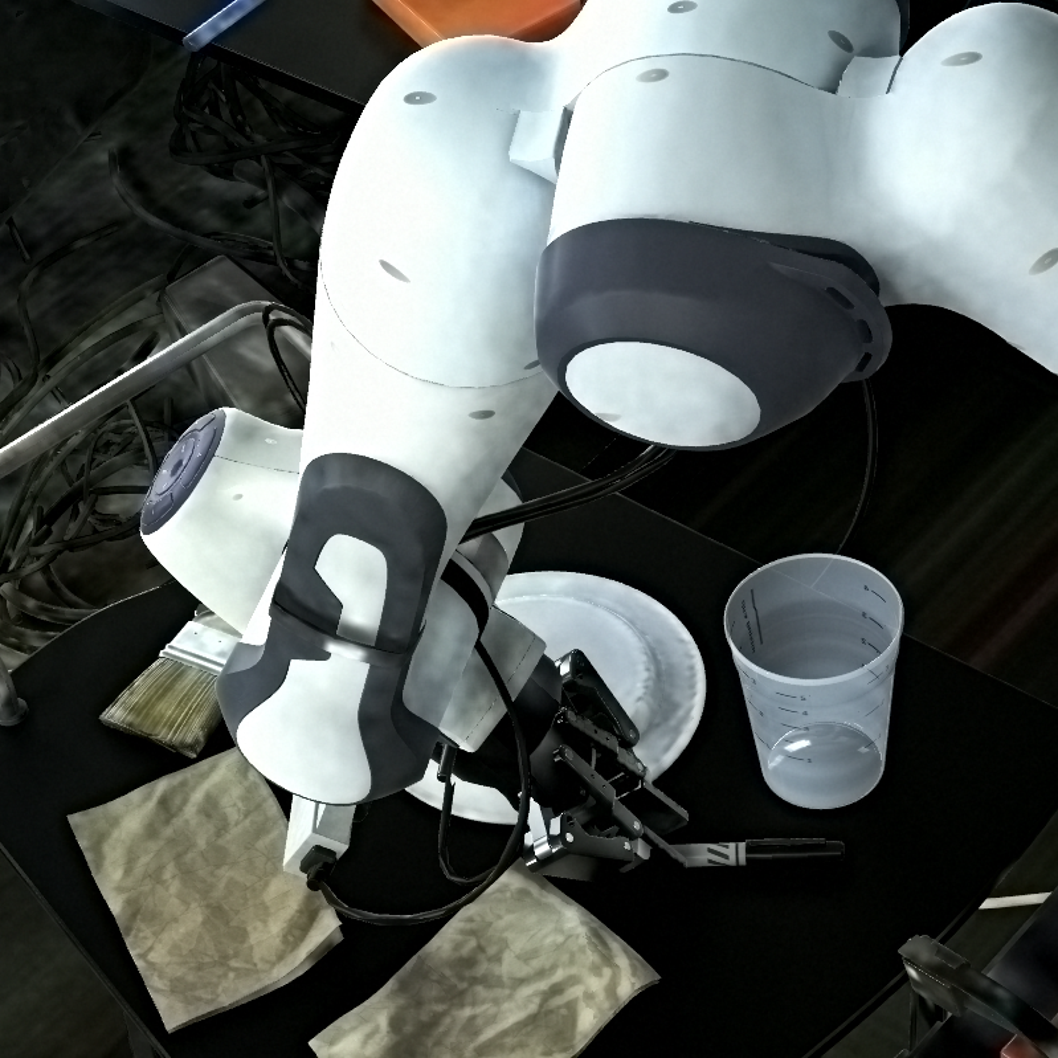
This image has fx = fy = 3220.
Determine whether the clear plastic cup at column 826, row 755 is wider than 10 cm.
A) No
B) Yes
A)

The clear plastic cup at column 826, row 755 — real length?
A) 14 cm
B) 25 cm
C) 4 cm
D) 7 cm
A)

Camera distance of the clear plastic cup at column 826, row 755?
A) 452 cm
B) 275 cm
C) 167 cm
C)

